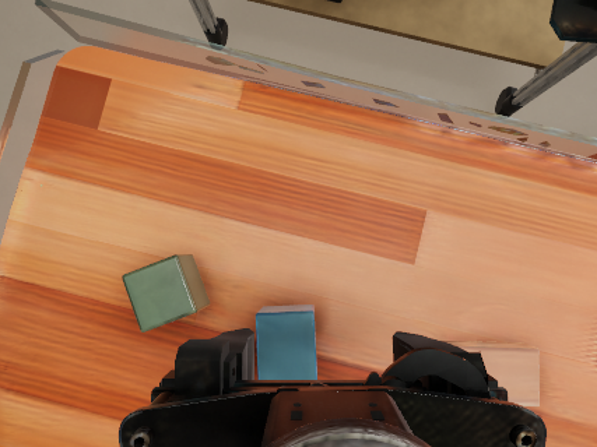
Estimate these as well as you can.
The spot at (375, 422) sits 0.065 m from the camera.
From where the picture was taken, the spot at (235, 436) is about 0.106 m away.
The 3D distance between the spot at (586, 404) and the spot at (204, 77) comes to 0.275 m.
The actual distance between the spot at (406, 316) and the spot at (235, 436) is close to 0.153 m.
